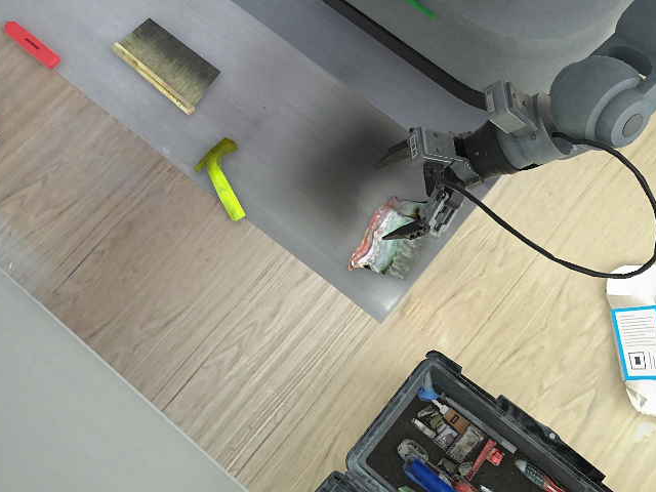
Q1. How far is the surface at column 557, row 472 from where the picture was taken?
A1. 1.045 metres

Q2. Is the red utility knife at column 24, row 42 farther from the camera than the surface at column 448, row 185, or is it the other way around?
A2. the red utility knife at column 24, row 42

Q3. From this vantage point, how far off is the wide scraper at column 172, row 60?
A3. 1.339 metres

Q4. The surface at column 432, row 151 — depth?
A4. 0.821 metres

